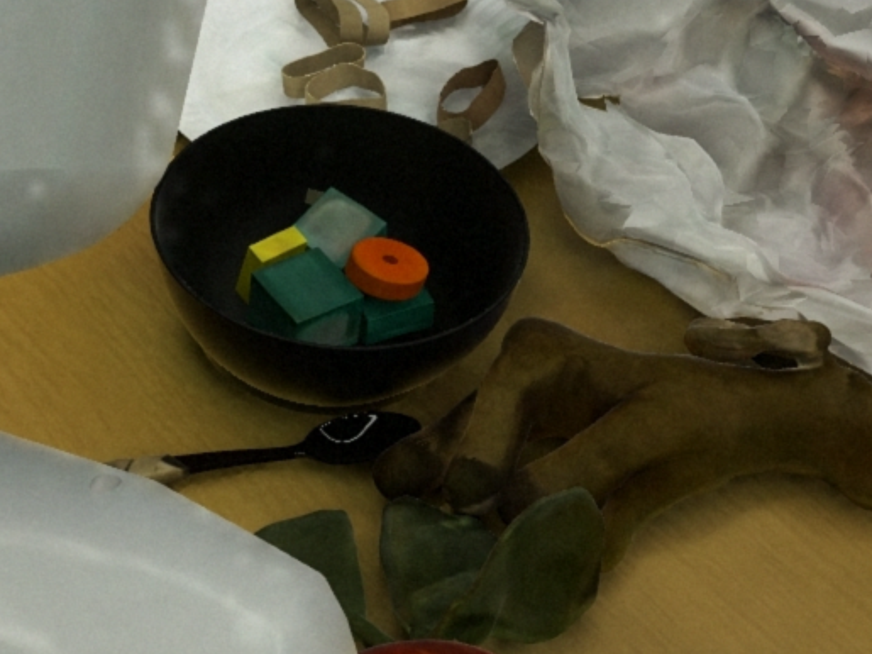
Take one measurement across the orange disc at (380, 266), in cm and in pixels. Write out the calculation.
Physical size ~ 3.6 cm
Edge pixels: (350, 251), (421, 286)
Apparent size = sqrt((421 - 350)**2 + (286 - 251)**2) = 79 px
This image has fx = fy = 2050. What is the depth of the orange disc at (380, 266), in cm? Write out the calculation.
Distance = focal length * physical size / apparent size = 2050 * 3.6 / 79 = 93.4 cm
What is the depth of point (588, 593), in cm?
83.2
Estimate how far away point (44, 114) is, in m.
0.41
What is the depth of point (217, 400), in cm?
92.9
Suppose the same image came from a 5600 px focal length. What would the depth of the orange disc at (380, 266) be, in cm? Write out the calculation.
Distance = focal length * physical size / apparent size = 5600 * 3.6 / 79 = 255.2 cm
